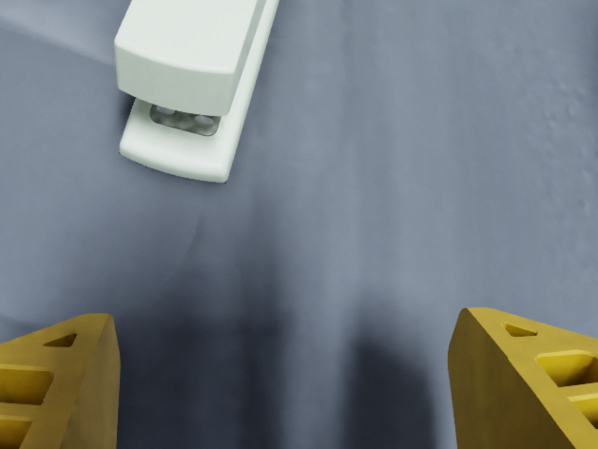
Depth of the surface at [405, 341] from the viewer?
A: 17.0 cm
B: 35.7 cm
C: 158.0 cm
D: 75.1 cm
A: 17.0 cm
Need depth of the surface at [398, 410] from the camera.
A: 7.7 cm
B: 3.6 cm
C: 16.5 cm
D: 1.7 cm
C: 16.5 cm
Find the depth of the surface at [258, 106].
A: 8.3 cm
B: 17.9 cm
B: 17.9 cm
